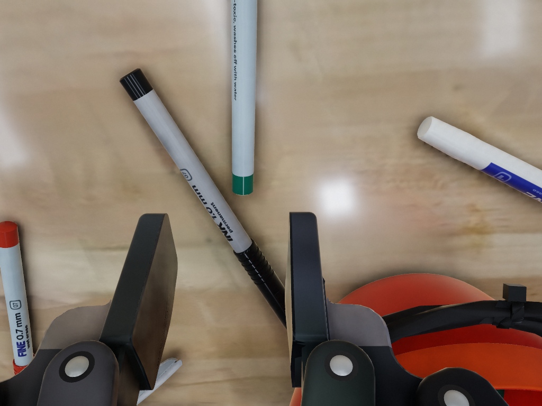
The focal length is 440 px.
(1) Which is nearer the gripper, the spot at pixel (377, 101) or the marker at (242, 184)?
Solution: the marker at (242, 184)
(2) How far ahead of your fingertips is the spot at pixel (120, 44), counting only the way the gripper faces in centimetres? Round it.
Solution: 8 cm
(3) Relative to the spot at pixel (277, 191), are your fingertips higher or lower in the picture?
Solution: lower
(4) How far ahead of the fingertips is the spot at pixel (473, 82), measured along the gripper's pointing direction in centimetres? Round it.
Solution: 8 cm
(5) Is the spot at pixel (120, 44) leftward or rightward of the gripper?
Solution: left
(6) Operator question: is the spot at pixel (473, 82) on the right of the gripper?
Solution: yes
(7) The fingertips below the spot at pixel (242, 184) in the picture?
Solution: yes
